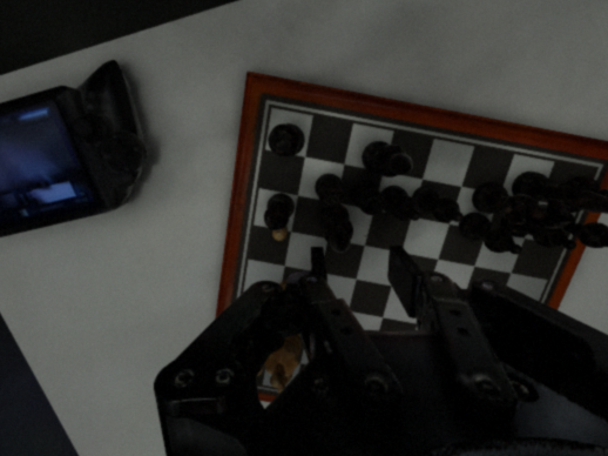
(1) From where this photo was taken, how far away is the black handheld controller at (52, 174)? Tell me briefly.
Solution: Its depth is about 263 millimetres.
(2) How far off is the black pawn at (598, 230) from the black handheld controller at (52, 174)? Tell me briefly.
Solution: Somewhere around 487 millimetres.
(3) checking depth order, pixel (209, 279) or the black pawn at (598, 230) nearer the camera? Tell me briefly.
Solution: The black pawn at (598, 230), I think.
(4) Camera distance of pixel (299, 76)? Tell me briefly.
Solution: Pixel (299, 76) sits about 269 millimetres away.
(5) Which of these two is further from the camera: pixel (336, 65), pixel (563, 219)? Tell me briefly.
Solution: I think pixel (336, 65).
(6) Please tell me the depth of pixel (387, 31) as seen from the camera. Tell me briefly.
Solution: 256 millimetres, roughly.
